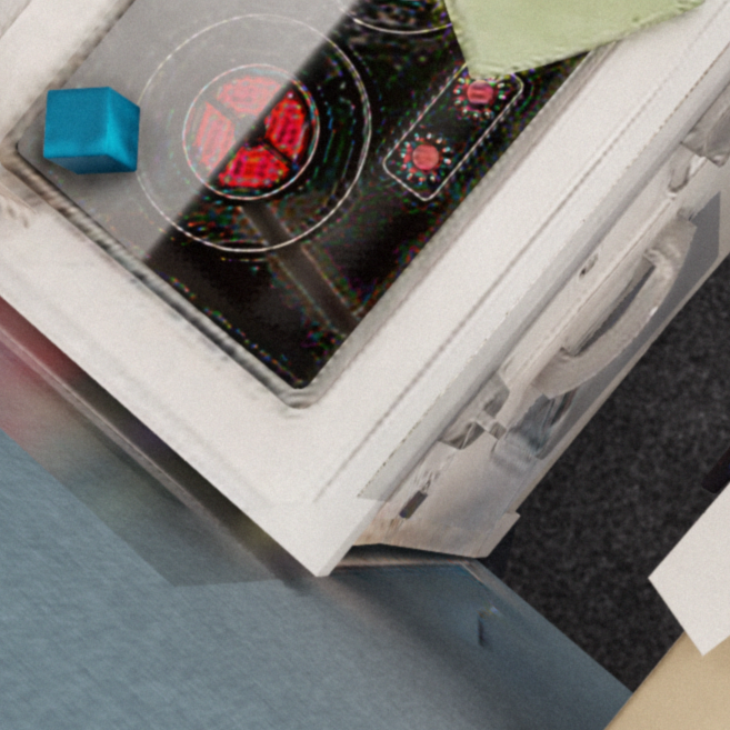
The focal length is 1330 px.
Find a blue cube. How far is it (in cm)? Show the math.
Position in the image: (107, 128)
Endpoints: (44, 130), (138, 130)
Span in the image = 138 - 44 = 94 px
Real span ≈ 4.1 cm
Distance from the camera = focal length * real span / span in the image = 1330 * 4.1 / 94 = 58.0 cm
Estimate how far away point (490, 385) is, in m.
0.62
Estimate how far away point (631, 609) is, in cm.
107.5
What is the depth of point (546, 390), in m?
0.73
